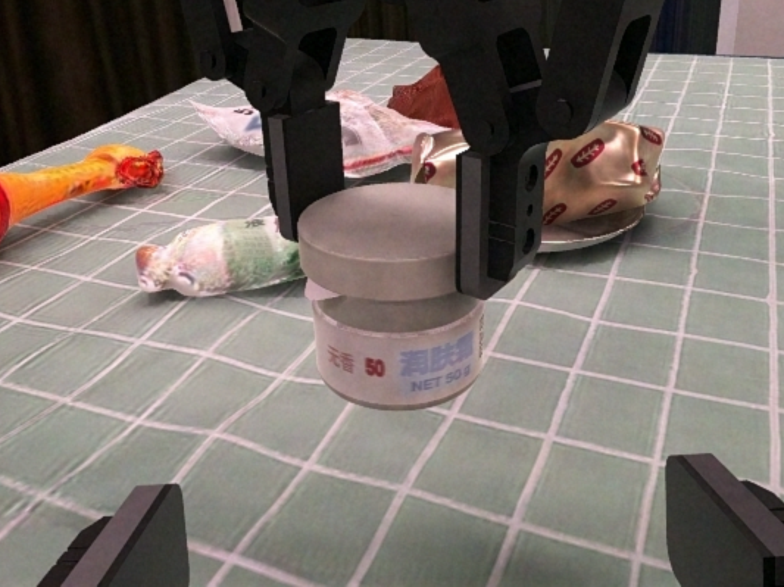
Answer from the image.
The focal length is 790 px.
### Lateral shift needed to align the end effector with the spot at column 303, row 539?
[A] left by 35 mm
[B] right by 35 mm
A

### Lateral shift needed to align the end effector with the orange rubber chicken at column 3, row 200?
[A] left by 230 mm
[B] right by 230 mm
A

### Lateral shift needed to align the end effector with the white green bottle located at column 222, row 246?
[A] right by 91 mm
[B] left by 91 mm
B

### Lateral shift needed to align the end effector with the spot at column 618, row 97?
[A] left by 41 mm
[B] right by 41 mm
B

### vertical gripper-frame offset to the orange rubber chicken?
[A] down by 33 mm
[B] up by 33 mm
B

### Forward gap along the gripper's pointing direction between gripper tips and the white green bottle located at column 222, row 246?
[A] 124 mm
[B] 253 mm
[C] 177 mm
B

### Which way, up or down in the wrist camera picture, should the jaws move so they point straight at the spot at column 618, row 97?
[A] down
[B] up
B

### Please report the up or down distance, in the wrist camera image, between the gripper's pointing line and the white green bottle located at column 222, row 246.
up by 14 mm

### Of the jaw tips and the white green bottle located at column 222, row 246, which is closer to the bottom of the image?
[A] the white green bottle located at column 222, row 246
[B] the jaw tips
B

